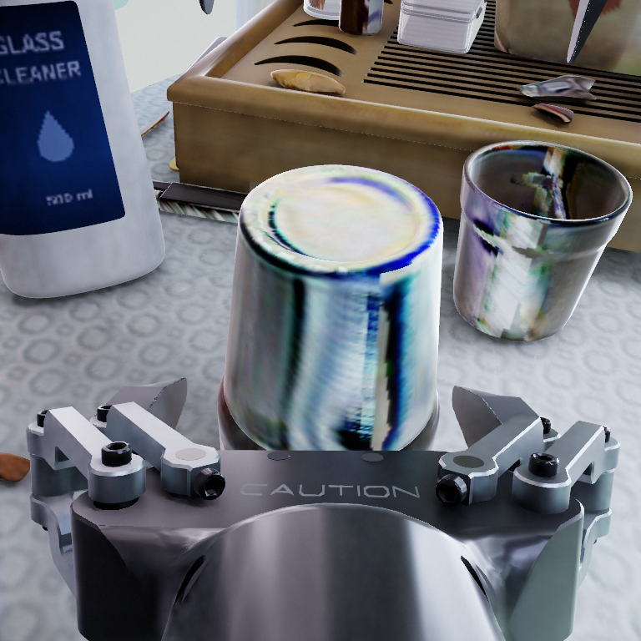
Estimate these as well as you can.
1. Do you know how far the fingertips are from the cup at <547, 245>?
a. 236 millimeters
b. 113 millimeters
b
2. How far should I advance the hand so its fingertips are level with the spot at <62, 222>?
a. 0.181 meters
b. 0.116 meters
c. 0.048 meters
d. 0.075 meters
d
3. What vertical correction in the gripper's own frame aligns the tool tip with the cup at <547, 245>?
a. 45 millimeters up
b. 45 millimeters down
a
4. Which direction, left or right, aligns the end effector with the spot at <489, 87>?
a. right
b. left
a
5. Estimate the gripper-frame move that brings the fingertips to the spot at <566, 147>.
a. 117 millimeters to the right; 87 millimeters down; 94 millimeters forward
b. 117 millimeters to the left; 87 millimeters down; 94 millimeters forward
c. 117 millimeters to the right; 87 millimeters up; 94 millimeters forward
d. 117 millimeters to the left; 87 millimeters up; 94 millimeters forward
c
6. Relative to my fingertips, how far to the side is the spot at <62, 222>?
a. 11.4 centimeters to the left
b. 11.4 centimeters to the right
a
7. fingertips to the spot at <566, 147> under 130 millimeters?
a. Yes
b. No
b
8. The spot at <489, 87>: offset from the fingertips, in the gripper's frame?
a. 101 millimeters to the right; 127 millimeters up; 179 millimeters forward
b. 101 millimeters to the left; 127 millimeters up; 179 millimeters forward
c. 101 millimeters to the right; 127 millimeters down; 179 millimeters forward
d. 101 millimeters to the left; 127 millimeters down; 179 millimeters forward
a
